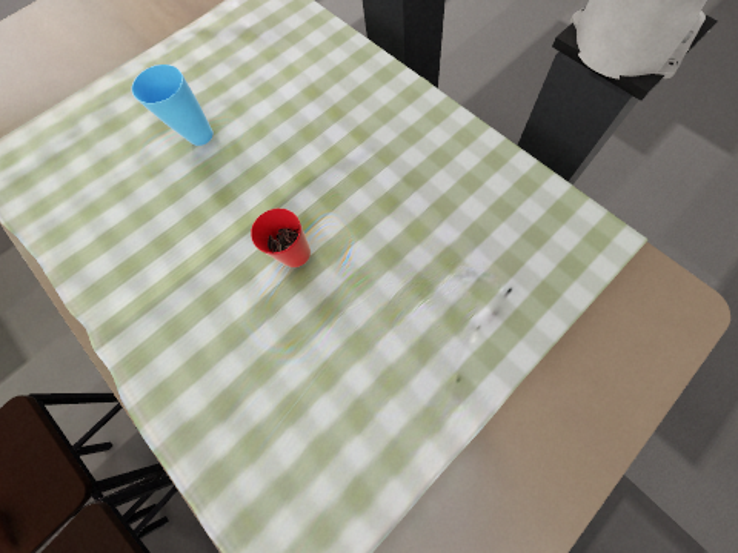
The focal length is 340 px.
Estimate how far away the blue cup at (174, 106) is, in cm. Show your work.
True size ≈ 6.6 cm
Edge pixels: (161, 120), (192, 89)
Apparent size = √((192 - 161)² + (120 - 89)²) = 44 px
Distance from the camera = focal length × true size / apparent size = 340 × 6.6 / 44 = 51.0 cm
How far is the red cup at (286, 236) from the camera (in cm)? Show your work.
True size ≈ 8.6 cm
Edge pixels: (255, 219), (310, 250)
Apparent size = √((310 - 255)² + (250 - 219)²) = 63 px
Distance from the camera = focal length × true size / apparent size = 340 × 8.6 / 63 = 46.4 cm
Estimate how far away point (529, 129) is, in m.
0.716
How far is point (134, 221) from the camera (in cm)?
55.7
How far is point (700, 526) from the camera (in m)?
1.030
